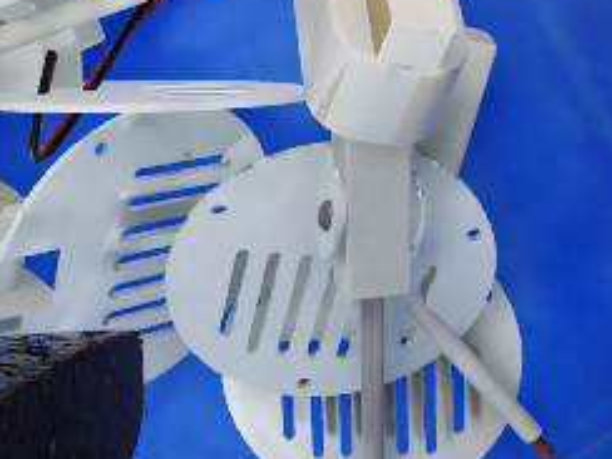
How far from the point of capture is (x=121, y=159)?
0.863 feet

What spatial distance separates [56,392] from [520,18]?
216mm

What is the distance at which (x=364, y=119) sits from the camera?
24.6 cm

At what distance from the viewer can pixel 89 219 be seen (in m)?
0.264

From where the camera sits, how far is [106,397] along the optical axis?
128mm

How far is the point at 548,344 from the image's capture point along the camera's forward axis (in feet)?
1.037

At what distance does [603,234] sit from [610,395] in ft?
0.135

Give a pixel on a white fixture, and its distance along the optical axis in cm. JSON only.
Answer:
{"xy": [41, 66], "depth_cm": 26.4}

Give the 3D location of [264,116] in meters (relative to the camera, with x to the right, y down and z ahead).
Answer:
(-0.010, -0.027, 0.306)

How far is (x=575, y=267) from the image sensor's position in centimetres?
31.3

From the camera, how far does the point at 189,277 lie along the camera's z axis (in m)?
0.284

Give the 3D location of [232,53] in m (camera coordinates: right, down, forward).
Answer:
(-0.017, -0.041, 0.303)

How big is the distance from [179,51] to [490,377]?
107 mm

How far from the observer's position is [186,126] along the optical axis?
27.2cm
